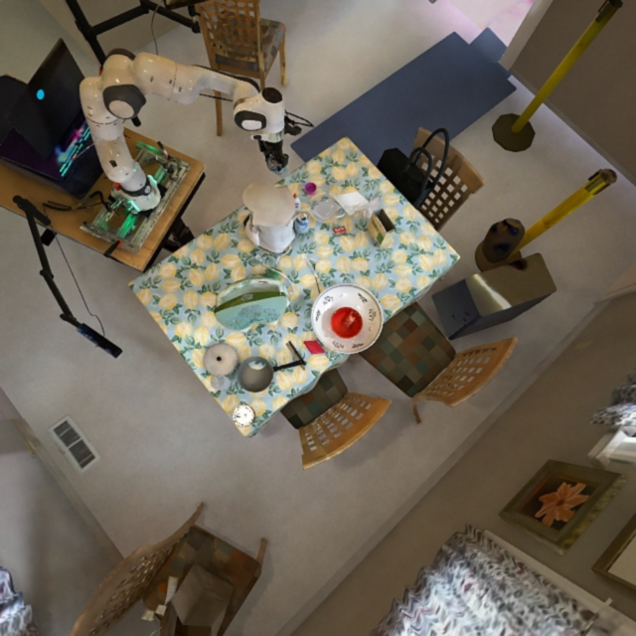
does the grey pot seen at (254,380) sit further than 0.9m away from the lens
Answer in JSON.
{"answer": true}
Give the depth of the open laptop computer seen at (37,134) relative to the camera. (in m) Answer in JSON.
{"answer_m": 1.50}
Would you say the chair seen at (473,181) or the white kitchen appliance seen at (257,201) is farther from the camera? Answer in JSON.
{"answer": "chair"}
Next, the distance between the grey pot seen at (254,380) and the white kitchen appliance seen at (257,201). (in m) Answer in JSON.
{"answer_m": 0.78}
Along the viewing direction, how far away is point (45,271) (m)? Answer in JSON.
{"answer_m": 1.52}
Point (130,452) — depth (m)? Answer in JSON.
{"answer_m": 2.35}
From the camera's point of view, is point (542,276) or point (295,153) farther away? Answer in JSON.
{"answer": "point (295,153)"}
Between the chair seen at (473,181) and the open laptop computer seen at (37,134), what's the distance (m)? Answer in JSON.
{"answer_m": 1.88}
